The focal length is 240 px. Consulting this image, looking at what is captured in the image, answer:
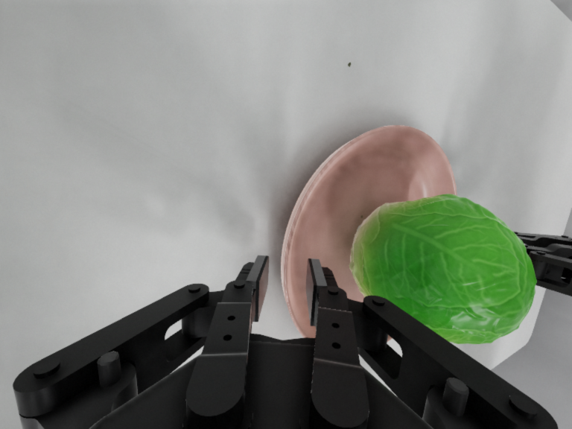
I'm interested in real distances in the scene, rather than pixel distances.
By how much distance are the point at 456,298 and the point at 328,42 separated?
182mm

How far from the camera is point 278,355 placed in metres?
0.072

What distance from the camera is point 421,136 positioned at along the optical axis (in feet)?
0.651

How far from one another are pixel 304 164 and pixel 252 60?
75mm

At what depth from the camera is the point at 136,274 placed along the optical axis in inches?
5.70

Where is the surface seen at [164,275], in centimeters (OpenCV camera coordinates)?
(-7.7, 3.9, 15.2)

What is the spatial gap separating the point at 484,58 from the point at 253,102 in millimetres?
273

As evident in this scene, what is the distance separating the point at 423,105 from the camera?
9.05 inches

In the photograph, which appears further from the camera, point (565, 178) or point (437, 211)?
point (565, 178)

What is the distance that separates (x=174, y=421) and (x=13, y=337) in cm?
13.8

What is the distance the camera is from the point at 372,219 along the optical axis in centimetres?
17.3

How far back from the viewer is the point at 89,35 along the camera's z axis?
113 millimetres

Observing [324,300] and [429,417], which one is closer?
[429,417]

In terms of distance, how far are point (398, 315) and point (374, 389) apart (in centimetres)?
3.7

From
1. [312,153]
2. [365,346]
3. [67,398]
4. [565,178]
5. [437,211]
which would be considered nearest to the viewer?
[67,398]

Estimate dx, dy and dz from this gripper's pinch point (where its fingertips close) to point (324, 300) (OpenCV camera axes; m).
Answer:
(0.015, -0.002, -0.047)

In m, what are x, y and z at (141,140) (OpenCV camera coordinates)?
(-0.079, -0.041, 0.132)

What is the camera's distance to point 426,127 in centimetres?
23.9

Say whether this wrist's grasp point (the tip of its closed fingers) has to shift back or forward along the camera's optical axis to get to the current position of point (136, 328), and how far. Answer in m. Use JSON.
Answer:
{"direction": "back", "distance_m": 0.069}

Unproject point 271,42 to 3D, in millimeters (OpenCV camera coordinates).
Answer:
(-9, -109, 152)

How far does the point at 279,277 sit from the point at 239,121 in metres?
0.120

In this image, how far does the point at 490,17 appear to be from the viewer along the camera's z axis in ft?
0.815

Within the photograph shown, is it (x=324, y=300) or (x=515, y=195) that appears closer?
(x=324, y=300)

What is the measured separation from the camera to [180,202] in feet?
0.485

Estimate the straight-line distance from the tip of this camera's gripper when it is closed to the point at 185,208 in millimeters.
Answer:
76

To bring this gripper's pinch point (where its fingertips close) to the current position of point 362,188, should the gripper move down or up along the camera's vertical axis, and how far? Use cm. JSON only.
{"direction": "up", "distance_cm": 6.1}

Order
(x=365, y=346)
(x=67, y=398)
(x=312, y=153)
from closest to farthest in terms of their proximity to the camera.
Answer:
(x=67, y=398), (x=365, y=346), (x=312, y=153)
